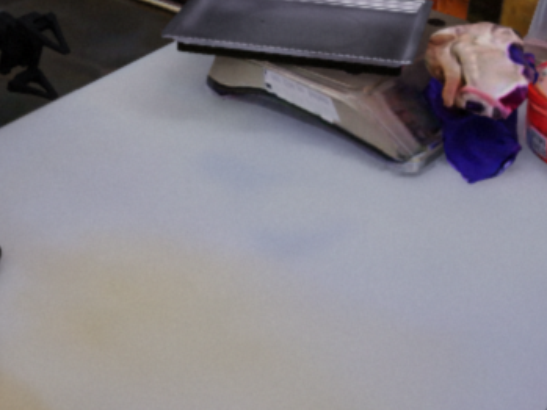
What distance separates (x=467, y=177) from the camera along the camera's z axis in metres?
1.544

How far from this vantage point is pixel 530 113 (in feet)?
5.272

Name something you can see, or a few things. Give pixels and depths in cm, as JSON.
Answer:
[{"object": "silver metal tray", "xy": [282, 16], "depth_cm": 172.2}, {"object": "purple cloth", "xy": [481, 135], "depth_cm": 157.2}]

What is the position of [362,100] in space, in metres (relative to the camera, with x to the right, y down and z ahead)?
(0.116, -0.135, 1.554)

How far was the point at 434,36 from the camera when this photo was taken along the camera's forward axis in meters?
1.643

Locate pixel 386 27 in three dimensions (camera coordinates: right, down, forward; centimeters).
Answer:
(16.0, -25.3, 169.5)

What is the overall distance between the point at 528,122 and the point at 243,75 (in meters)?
0.394

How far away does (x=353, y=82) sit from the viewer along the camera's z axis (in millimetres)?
1578

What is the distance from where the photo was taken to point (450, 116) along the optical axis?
158.0 cm

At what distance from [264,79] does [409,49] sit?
0.668ft

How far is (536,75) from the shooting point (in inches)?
63.99

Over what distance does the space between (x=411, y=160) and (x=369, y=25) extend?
0.867ft

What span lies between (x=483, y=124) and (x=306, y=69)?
0.806 feet

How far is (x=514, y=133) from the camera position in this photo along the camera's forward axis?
159.2 centimetres

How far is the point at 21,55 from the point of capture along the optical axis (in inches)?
76.41
